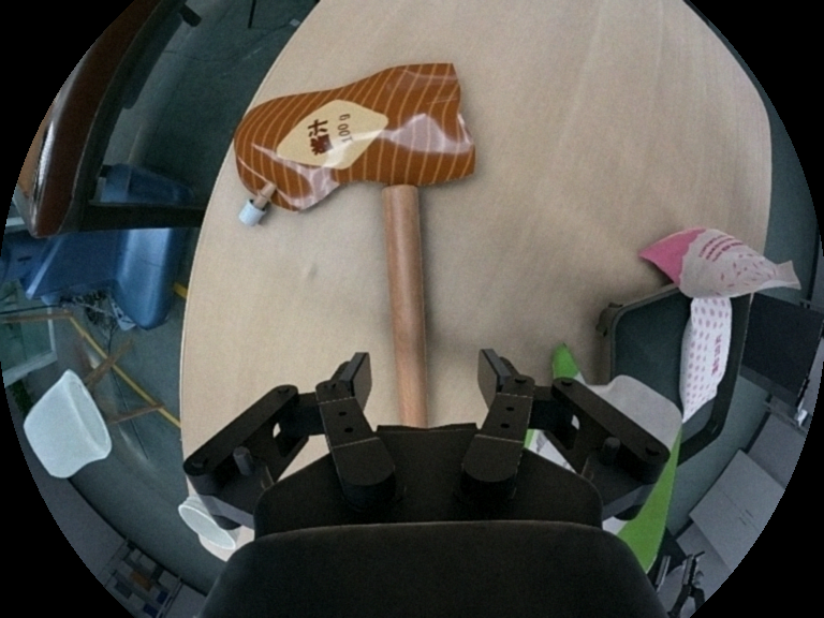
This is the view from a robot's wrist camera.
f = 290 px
[INFO] the brown sauce pouch @ 308,159 up/down from approach axis (gripper frame): up by 13cm
[INFO] fingertip distance (the spot at pixel 441,172): 13cm
[INFO] required lateral move for the wooden rolling pin @ 398,278: left
[INFO] TCP correction for the spot at pixel 667,137: right by 26cm, then up by 20cm
